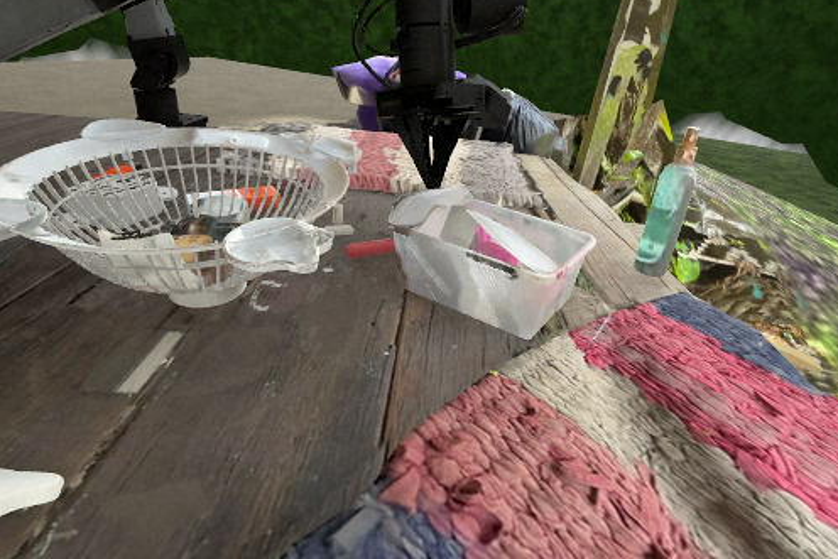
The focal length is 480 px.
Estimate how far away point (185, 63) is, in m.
0.792
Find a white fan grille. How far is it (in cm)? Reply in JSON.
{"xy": [212, 274], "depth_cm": 35.3}
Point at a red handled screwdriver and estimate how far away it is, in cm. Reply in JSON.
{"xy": [360, 252], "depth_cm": 48.3}
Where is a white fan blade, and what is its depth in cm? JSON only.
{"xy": [455, 225], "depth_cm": 40.8}
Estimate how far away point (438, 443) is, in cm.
27.0
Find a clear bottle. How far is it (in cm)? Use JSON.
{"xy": [676, 189], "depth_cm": 47.1}
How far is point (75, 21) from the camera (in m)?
0.379
